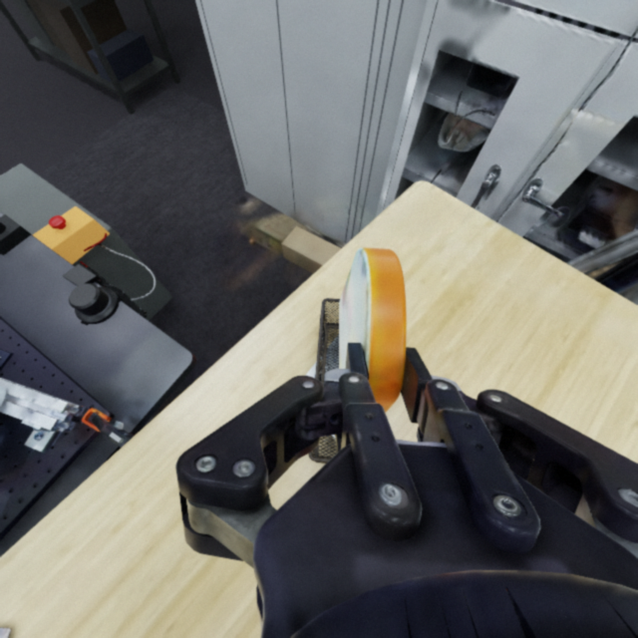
Operator: In this picture, how far from the camera is the black mesh organizer at <328, 326>? Report lengths in centimeters.
Robot: 37cm.
Operator: What is the true 3D distance from pixel <21, 517> to the black mesh organizer at <328, 326>? Report lengths in centimeters.
Robot: 57cm.
Operator: how far away is pixel <463, 32> from pixel <31, 520>
Report lengths in centimeters.
Robot: 120cm.
